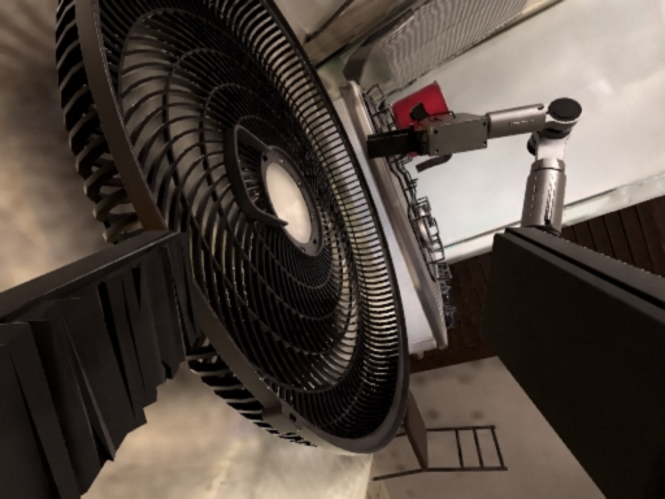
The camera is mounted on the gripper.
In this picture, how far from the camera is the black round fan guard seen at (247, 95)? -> About 36.0 cm
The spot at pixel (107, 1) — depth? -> About 21.7 cm
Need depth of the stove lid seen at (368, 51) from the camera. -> About 60.8 cm
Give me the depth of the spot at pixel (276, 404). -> About 15.6 cm
